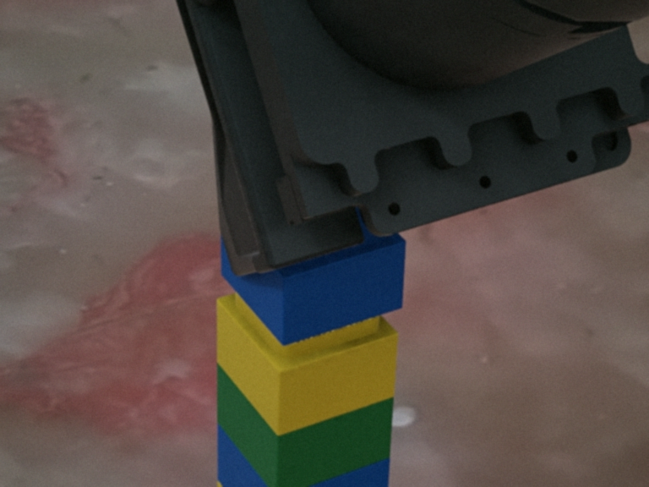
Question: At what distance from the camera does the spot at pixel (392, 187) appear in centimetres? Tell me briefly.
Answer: Roughly 34.6 centimetres.

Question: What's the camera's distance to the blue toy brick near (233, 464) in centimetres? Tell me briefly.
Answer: It's roughly 46.6 centimetres from the lens.

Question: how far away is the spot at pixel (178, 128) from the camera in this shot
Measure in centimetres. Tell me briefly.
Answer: It's 69.5 centimetres away.

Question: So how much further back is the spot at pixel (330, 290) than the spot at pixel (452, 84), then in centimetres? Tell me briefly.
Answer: The spot at pixel (330, 290) is 8.2 centimetres farther back.

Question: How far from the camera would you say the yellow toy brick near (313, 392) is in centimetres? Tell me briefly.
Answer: It's about 43.4 centimetres away.

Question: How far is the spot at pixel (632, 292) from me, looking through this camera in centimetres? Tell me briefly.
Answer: Its depth is about 61.9 centimetres.

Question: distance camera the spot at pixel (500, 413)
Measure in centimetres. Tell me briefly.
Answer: Roughly 56.6 centimetres.

